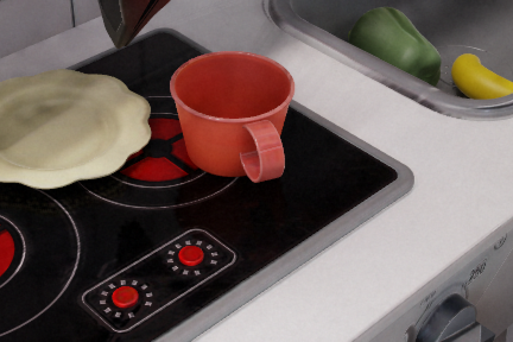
### the red cup how wide
About 50 mm.

### The red cup located at (248, 125) is how far from the pale yellow plate located at (84, 130)?
About 99 mm.

